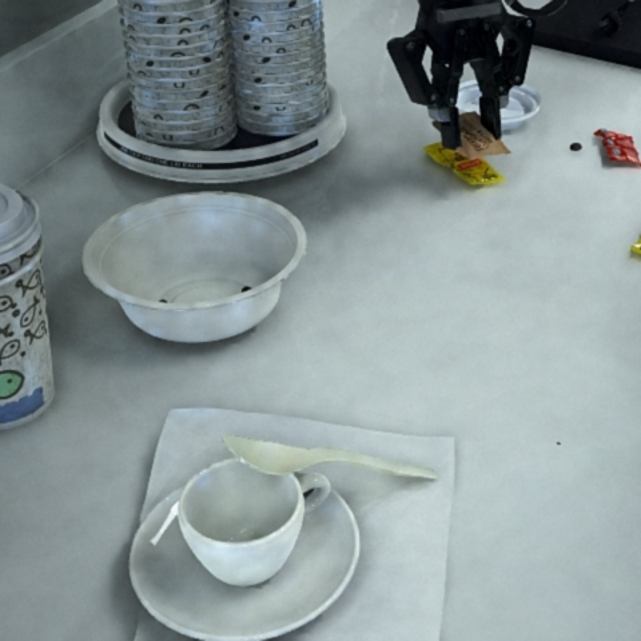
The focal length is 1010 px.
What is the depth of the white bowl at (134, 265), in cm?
68.3
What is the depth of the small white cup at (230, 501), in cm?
54.3
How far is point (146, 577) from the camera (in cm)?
52.4
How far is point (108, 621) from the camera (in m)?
0.521
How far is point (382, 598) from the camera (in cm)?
53.5
